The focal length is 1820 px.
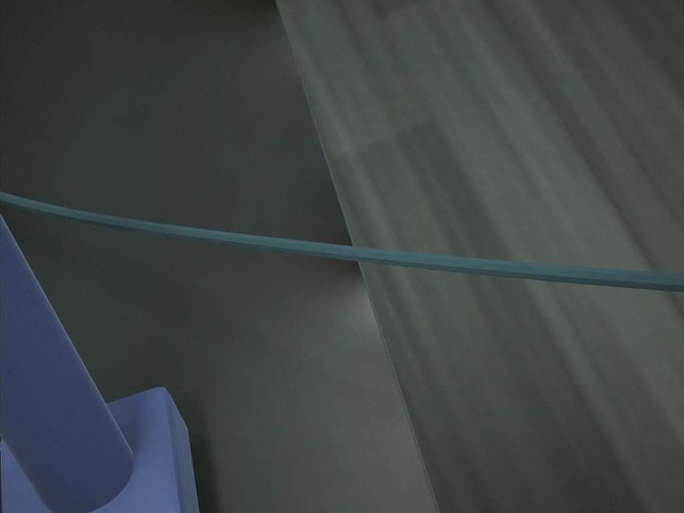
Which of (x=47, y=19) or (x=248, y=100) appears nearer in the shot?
(x=248, y=100)

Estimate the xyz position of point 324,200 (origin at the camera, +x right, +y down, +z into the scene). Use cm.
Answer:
(-0.7, -2.2, 70.2)

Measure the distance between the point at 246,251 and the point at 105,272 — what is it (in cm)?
5.8

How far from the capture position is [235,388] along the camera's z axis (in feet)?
2.109

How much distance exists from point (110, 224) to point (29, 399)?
0.106 m

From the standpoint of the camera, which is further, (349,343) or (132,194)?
(132,194)

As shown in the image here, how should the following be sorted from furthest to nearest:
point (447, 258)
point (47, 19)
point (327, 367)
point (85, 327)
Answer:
point (47, 19) → point (85, 327) → point (327, 367) → point (447, 258)

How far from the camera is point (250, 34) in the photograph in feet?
2.611

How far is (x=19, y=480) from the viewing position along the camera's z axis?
59.4 cm

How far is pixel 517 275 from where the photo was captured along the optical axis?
18.39 inches

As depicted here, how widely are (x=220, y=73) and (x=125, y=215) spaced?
8.8 centimetres

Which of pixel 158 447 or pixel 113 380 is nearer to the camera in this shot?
pixel 158 447

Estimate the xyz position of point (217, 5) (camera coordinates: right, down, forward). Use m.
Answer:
(-0.056, -0.113, 0.819)

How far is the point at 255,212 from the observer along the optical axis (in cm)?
70.9

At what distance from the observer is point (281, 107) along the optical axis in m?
0.752

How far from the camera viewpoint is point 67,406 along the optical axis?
21.60 inches

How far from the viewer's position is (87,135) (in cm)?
77.5

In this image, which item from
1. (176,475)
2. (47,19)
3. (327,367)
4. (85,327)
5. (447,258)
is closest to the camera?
(447,258)

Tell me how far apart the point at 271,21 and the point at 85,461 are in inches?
11.51

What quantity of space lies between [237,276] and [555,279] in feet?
0.812

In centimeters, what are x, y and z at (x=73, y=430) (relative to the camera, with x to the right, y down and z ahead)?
(-8.2, 5.3, 55.4)

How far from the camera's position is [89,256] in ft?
2.353

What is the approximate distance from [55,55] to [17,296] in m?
0.324
